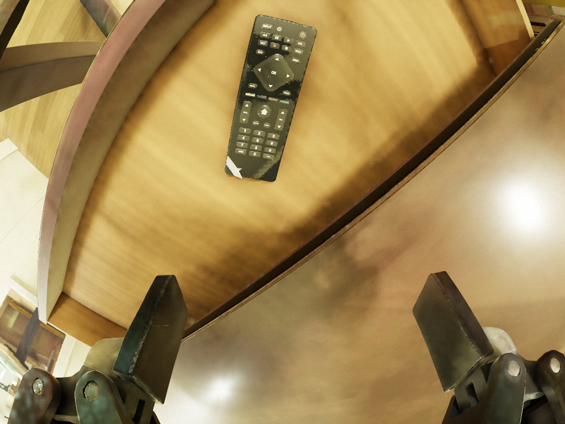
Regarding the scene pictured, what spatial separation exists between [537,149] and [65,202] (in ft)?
1.376

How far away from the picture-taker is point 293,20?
18.6 centimetres

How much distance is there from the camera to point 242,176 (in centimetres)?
25.1

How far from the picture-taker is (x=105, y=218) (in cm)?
29.0

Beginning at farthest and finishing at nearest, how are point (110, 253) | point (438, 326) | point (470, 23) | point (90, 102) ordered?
point (110, 253)
point (470, 23)
point (90, 102)
point (438, 326)

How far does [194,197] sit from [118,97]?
152 mm

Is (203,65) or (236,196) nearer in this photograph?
(203,65)

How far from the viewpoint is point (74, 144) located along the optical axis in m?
0.145

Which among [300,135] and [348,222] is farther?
[300,135]

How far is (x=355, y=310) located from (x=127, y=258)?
13.64 inches

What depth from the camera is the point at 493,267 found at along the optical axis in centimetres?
12.2

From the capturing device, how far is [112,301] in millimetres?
400

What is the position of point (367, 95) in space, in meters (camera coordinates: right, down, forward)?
(0.091, -0.125, 0.235)

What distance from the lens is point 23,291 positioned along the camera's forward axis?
0.522m

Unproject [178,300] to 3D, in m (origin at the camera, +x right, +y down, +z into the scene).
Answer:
(-0.035, 0.030, 0.073)

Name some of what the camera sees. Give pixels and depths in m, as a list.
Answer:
- black remote control [265,64]: 0.187 m

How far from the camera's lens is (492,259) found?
0.401 ft

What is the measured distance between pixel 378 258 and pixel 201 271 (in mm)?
287
